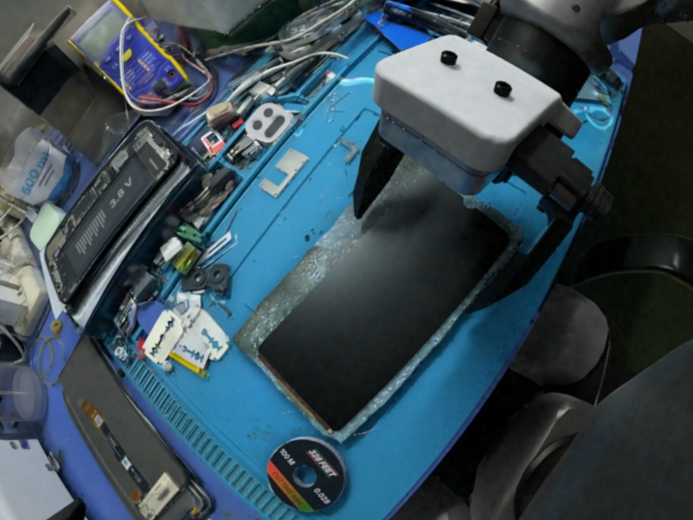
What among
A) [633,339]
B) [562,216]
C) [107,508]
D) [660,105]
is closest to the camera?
[562,216]

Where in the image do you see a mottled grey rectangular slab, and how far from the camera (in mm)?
[256,333], 219 mm

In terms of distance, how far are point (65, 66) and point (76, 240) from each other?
18.5cm

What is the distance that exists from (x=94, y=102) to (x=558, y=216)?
413 millimetres

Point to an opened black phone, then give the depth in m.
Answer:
(85, 242), 0.224 m

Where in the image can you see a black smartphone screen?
[423, 269]

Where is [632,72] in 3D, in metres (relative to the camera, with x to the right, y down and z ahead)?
(0.286, -0.187, 0.237)

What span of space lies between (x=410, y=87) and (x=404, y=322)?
14.4 centimetres

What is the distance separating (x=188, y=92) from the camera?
0.299 meters

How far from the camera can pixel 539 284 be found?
0.674 feet

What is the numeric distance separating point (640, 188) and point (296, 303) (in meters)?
1.288

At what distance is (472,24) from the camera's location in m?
0.136

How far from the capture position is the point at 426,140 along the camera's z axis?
3.91 inches

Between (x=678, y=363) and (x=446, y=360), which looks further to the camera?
(x=446, y=360)

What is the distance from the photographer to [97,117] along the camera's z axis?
0.283 metres

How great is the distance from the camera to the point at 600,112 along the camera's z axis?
23.0 cm

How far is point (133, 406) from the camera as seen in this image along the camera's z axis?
0.220 metres

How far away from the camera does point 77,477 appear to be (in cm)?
22.1

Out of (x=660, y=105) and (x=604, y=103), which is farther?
(x=660, y=105)

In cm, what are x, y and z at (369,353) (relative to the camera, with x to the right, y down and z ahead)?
(1.3, 5.5, 20.2)
